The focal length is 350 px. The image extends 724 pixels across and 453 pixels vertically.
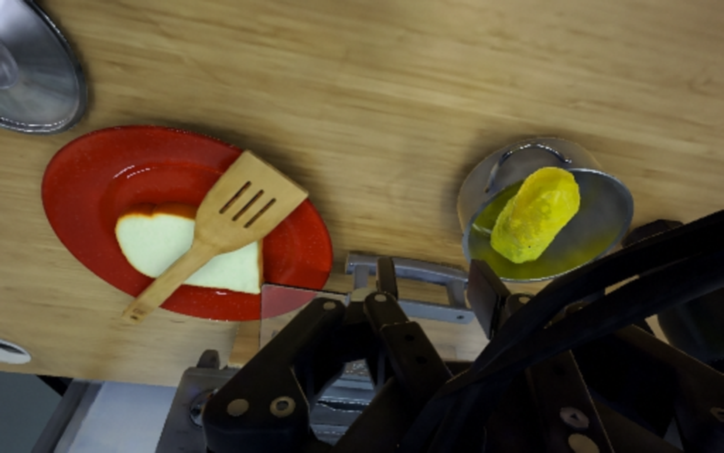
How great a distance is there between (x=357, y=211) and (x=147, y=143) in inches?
6.94

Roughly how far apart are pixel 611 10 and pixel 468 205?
0.147m

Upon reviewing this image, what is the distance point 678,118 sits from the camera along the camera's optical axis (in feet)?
0.851

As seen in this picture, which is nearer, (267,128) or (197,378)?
(267,128)

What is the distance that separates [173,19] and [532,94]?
0.245 meters

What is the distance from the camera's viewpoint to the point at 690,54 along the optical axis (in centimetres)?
22.9

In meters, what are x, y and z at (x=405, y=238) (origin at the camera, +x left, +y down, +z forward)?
(-0.044, 0.012, 0.354)

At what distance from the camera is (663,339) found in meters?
0.488

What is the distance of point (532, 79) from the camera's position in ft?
0.794

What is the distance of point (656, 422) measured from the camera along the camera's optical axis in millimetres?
101

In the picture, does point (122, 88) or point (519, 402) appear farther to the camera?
point (122, 88)

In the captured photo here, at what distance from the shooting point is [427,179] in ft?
0.992

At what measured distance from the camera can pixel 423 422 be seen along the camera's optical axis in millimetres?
65

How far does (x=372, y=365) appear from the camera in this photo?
0.126 m

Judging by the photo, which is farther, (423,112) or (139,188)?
(139,188)

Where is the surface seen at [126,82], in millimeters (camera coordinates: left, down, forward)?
(168, -102, 249)

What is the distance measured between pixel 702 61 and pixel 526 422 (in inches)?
11.27
